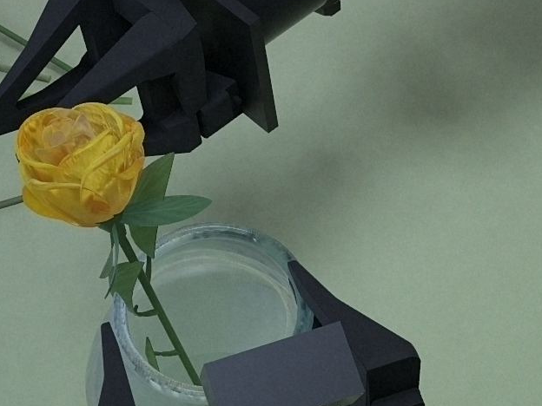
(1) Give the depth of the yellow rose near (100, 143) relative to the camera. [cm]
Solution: ~50.7 cm.
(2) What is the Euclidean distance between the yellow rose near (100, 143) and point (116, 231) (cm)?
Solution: ~4.1 cm.
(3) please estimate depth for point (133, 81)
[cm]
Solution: ~58.3 cm.
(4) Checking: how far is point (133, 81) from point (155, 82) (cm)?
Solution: ~1.6 cm.
